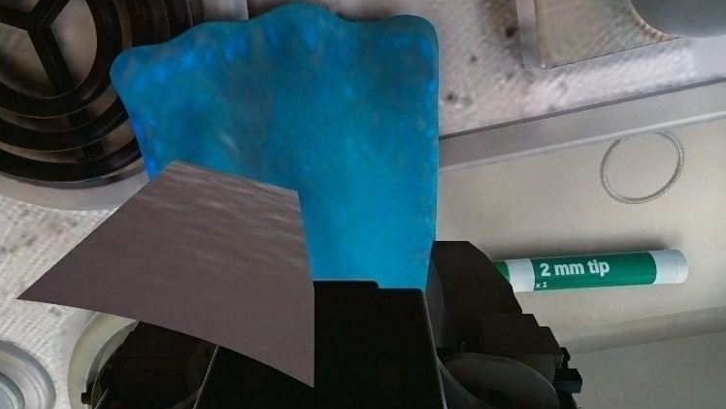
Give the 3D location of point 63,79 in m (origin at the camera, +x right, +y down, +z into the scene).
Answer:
(-0.098, -0.041, 0.160)

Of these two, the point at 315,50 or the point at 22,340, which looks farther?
the point at 22,340

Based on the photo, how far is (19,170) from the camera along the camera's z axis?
0.164 meters

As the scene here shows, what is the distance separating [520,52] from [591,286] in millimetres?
148

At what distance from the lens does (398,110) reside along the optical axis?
162 mm

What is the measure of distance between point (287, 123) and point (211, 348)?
7.5 centimetres

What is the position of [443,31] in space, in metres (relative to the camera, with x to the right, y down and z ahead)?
(0.027, -0.058, 0.162)

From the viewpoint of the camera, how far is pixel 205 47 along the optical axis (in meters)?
0.144

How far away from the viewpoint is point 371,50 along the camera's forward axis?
0.516 feet

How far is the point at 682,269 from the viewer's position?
25.1cm

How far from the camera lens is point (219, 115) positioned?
155mm

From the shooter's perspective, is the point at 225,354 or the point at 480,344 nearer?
the point at 225,354

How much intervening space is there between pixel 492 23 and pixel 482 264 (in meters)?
0.084

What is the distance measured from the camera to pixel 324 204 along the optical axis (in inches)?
6.75

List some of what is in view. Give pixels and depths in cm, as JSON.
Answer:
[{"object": "green marker", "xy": [577, 269], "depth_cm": 25.4}]

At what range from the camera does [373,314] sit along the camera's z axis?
0.066 meters

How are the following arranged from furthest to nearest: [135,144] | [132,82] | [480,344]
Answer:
[135,144], [132,82], [480,344]

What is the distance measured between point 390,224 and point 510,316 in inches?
3.07
